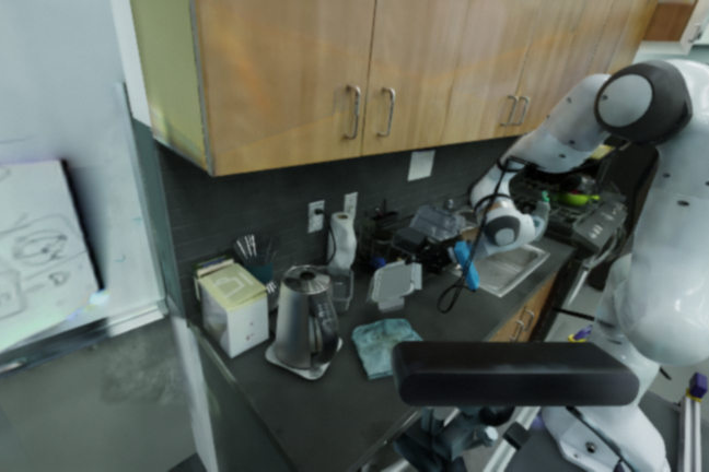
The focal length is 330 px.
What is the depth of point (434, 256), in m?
0.95
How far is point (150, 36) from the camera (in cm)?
58.5
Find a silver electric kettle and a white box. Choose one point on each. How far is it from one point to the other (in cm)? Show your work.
Silver electric kettle: pixel (309, 301), depth ≈ 73.4 cm
White box: pixel (235, 322), depth ≈ 80.6 cm
Offset in the image plane ≈ 20.1 cm
Depth offset = 80.6 - 73.4 = 7.2 cm
Straight-line distance = sqrt(offset in the image plane^2 + depth offset^2) = sqrt(20.1^2 + 7.2^2) = 21.4 cm
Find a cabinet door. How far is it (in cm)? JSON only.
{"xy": [498, 59], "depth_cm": 104.7}
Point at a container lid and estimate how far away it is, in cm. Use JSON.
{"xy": [394, 291], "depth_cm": 89.9}
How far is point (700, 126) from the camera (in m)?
0.44
